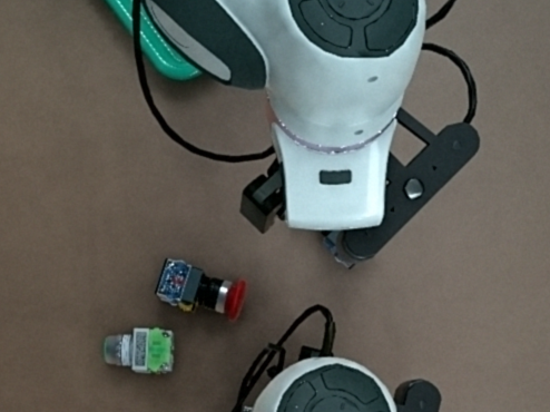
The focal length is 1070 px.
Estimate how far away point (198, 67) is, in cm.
66.0
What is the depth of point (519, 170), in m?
0.999
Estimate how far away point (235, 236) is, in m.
1.012
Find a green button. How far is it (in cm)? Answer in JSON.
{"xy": [149, 354], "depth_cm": 97.6}
